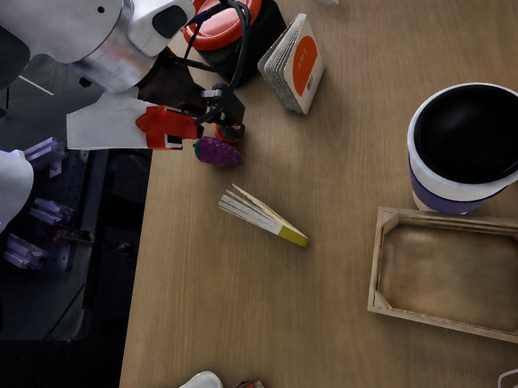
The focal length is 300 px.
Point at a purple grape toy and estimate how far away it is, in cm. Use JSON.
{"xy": [217, 147], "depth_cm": 45.2}
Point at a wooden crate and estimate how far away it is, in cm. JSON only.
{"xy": [447, 281], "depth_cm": 33.5}
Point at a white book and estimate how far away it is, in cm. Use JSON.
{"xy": [299, 57], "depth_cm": 39.6}
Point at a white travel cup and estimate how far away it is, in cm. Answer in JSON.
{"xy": [457, 199], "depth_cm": 24.4}
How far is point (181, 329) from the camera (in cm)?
42.7
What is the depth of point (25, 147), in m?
0.767
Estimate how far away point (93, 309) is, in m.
1.461
